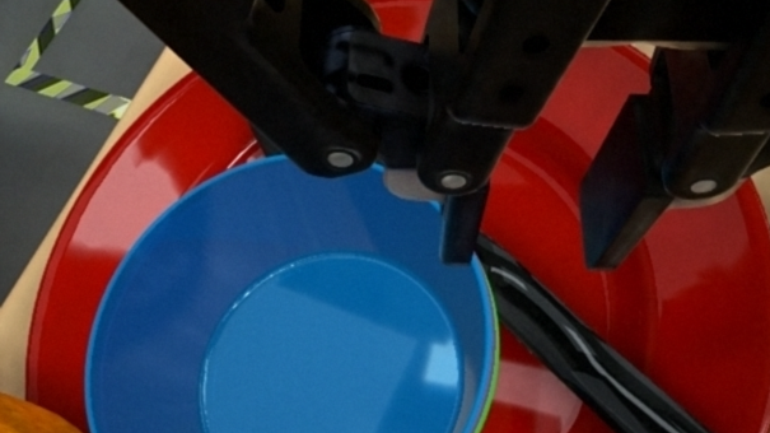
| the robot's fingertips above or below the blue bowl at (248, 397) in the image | above |
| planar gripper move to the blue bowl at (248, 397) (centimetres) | left 7.7; down 1.6 |
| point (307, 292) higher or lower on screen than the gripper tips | lower |
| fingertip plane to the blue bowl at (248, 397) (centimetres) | 10.0 |
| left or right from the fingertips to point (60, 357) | left |
